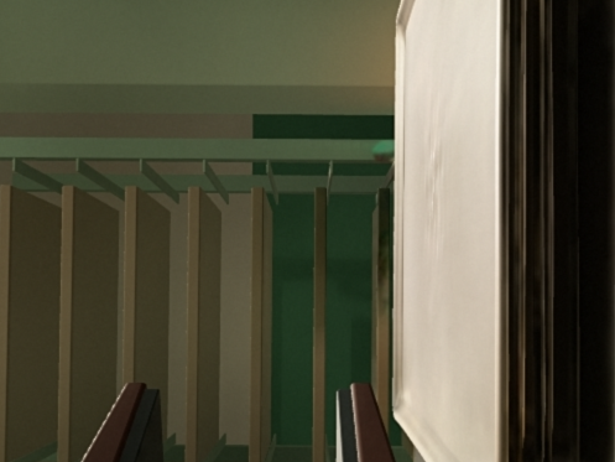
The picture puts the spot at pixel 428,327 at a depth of 0.627m.
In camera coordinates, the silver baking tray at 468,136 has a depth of 0.477m.
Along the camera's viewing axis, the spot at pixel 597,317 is 0.430m out.
